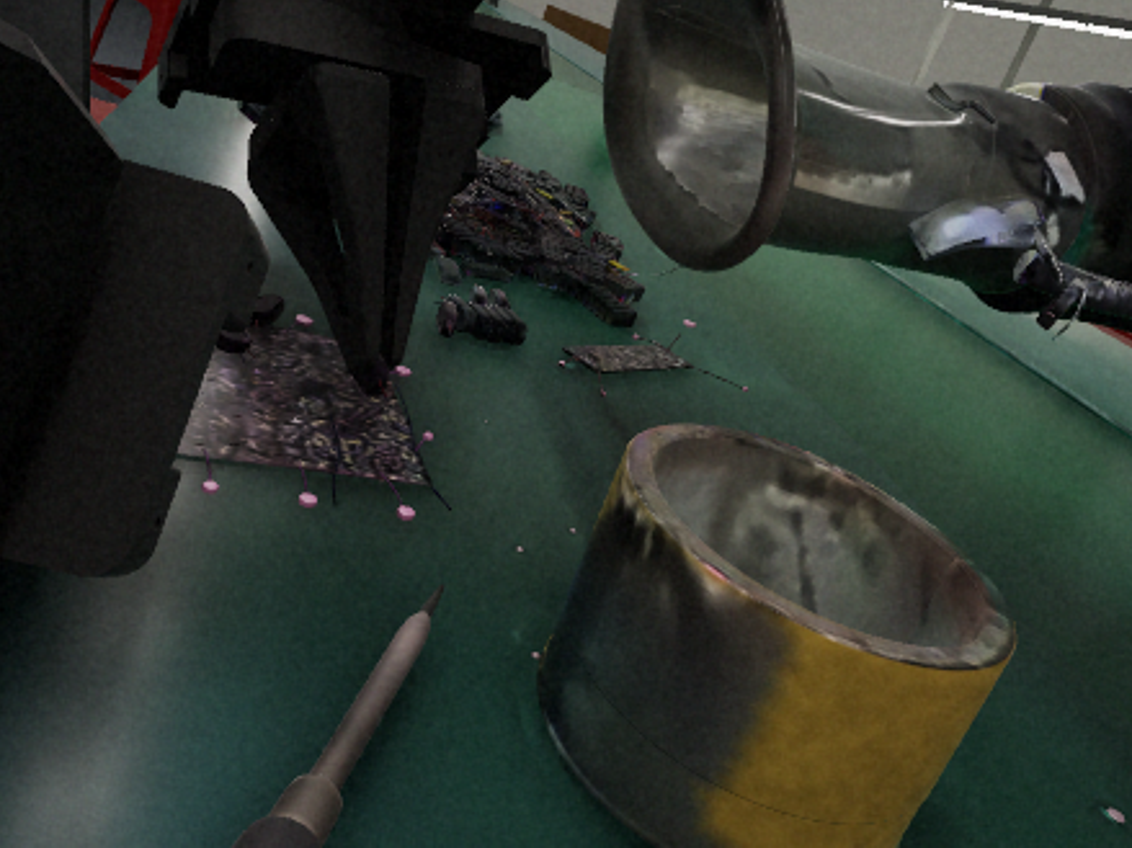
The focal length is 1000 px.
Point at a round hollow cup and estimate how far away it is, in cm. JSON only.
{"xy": [700, 640], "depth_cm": 18.5}
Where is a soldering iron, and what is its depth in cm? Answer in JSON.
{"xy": [321, 805], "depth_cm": 15.6}
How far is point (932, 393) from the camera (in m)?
0.649
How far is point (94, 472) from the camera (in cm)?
15.4
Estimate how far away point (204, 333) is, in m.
0.161
